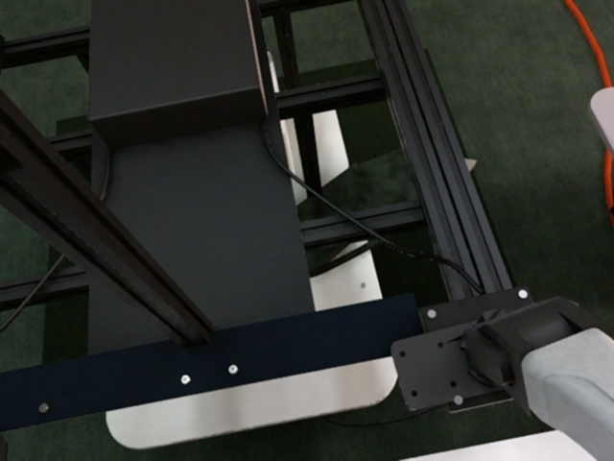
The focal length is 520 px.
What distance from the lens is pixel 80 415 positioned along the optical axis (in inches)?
21.72

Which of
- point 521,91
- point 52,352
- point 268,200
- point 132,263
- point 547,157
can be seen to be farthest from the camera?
point 521,91

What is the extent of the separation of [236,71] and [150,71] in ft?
0.392

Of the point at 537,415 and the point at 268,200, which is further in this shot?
the point at 268,200

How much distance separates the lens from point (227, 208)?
67.7cm

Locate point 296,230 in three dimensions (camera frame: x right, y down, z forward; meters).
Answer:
(-0.013, 0.001, 0.654)

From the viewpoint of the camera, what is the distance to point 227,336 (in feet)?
1.887

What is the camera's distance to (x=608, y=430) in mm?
309

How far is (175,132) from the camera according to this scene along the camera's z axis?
721 millimetres

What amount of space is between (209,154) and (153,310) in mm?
308

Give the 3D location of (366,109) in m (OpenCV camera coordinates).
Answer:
(0.194, -0.400, 1.710)

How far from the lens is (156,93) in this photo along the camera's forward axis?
68.3 cm

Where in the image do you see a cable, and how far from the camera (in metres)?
[430, 257], 0.575 metres

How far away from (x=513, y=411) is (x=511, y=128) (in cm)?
85.5

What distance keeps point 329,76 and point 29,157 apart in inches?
63.67

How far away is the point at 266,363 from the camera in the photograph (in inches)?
21.98

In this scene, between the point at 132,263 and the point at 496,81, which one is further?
the point at 496,81

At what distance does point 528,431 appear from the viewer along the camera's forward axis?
1.245 metres
